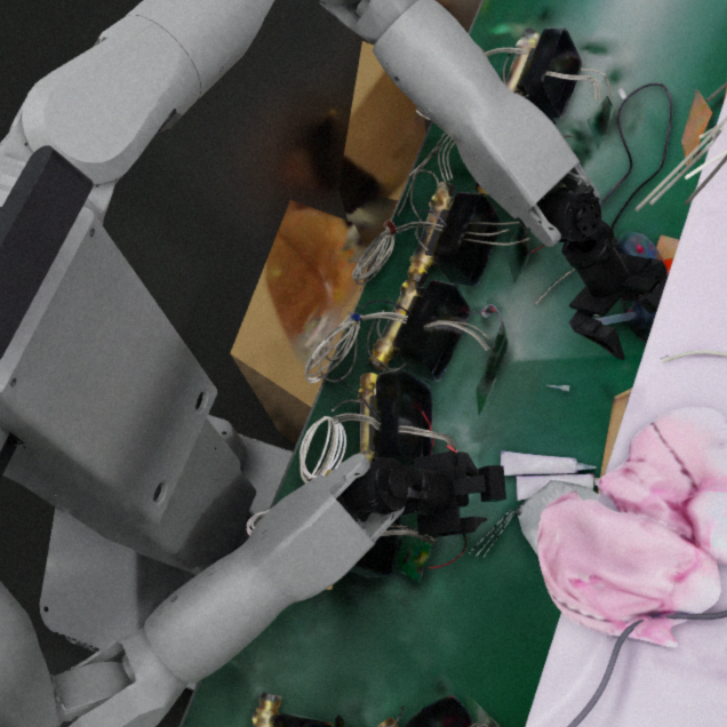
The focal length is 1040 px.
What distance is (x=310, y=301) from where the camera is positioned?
200.7 centimetres

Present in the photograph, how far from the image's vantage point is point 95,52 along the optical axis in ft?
3.52

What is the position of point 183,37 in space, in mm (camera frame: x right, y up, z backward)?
(-191, 345, -1114)

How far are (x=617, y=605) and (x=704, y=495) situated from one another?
0.434 feet

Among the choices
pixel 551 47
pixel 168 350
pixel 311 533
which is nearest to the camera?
pixel 168 350

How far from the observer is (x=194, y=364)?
1.20 metres

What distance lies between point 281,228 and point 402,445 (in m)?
0.71

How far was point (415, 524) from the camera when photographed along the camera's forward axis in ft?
4.98

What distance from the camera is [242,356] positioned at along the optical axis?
1979mm

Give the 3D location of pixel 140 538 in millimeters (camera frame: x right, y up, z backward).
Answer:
(-305, -239, -1418)

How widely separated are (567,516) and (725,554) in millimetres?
151

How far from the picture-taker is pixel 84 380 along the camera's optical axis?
3.209ft

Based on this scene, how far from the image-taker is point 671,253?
5.362 feet

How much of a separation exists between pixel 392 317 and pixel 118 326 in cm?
67.3

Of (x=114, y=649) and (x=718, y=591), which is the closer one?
(x=718, y=591)

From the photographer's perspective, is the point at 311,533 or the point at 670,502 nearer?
the point at 670,502

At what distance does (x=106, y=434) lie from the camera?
3.444 feet

